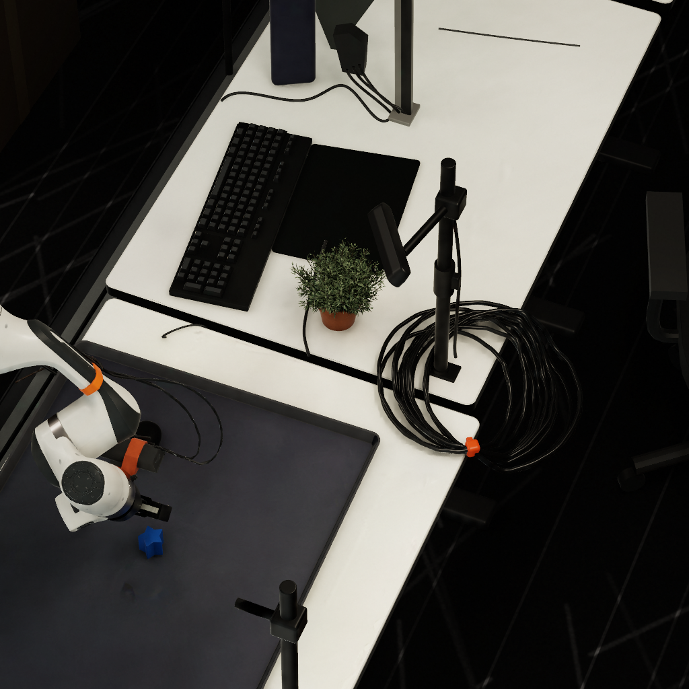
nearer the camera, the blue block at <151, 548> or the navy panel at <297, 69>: the blue block
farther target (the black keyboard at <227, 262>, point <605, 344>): point <605, 344>
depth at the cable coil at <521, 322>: 14.7 feet
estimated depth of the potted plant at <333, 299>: 14.5 feet
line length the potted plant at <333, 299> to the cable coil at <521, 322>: 1.2 feet
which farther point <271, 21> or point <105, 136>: point <105, 136>
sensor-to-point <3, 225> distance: 18.7 feet
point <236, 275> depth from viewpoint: 15.0 feet
